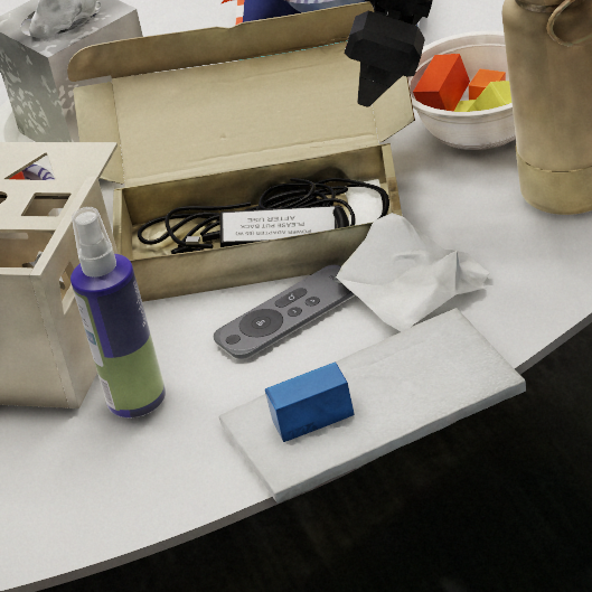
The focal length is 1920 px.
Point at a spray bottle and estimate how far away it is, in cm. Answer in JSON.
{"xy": [127, 334], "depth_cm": 155.3}
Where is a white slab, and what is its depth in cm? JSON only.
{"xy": [393, 373], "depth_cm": 158.1}
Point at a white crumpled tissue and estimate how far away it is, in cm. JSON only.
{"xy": [385, 263], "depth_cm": 169.2}
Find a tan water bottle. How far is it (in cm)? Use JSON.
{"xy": [556, 76], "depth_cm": 165.9}
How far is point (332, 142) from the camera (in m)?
1.811
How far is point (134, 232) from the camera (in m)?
1.822
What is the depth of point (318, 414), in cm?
153.4
